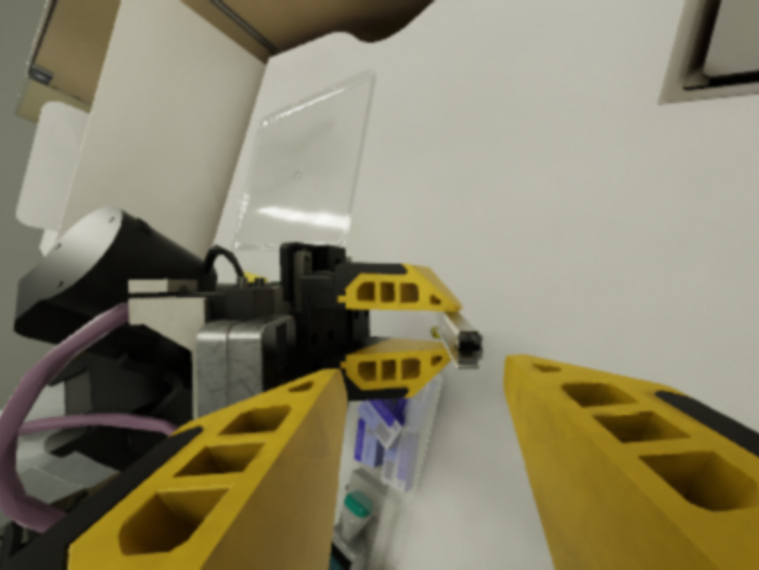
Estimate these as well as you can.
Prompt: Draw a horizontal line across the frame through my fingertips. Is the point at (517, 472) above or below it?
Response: below

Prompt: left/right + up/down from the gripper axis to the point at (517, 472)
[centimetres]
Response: 8 right and 18 down

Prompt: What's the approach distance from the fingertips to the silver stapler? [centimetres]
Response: 4

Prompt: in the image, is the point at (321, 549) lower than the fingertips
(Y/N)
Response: Y

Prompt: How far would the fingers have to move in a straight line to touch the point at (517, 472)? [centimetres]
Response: 21

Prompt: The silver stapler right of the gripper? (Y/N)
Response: Y

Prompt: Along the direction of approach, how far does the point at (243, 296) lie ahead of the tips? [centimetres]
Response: 4

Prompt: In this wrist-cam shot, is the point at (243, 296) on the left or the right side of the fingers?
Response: left

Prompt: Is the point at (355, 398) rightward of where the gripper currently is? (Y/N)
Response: N

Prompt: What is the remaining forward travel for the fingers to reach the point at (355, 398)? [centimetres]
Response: 5

